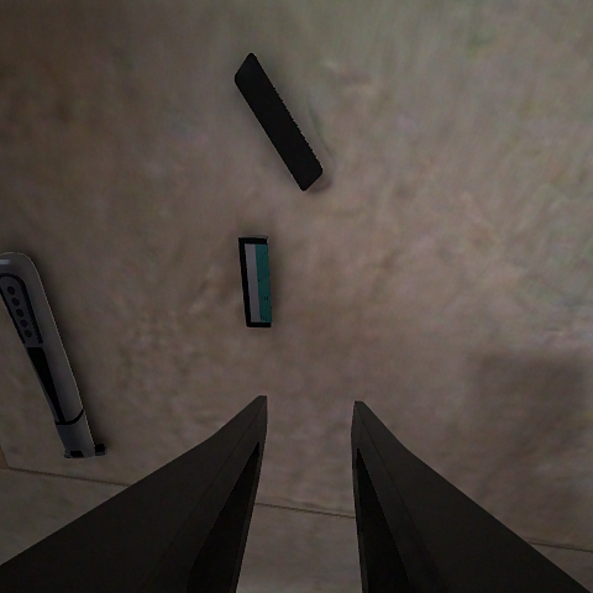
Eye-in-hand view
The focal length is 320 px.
In the photo, the razor cartridge at (252, 277) is found to the left of the gripper.
For a straight-on approach to the small black bar at (269, 99), shift the end effector 0.5 in to the left and 3.9 in up.
Centering the tool tip on the spot at pixel (43, 414) calls for a sideways translation of 5.7 in to the left.
